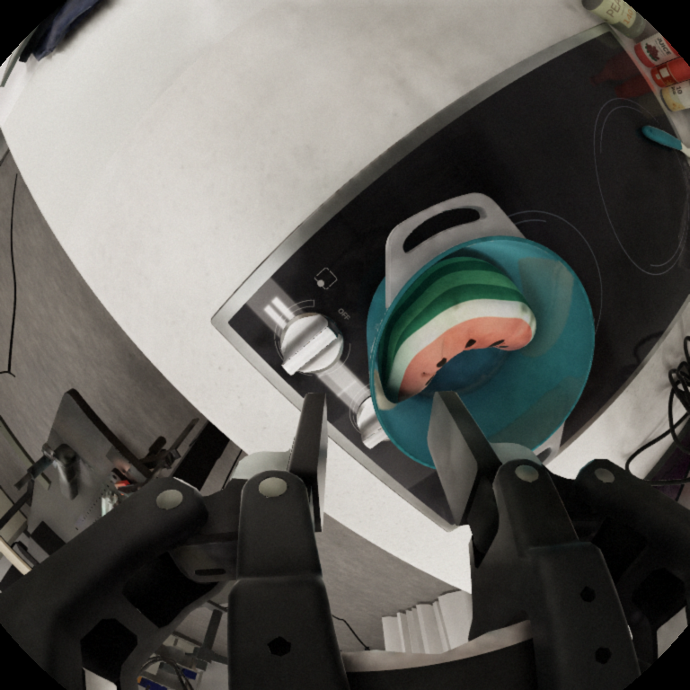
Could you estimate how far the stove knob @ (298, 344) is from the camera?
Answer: 7.6 inches
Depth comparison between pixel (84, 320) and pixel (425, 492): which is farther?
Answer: pixel (84, 320)
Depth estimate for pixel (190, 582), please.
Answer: 1.7 inches
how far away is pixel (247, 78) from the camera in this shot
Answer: 5.8 inches
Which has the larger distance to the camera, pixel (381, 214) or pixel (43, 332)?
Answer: pixel (43, 332)
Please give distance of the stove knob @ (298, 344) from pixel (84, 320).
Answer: 60.7 inches
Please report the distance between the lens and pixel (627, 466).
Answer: 9.3 inches
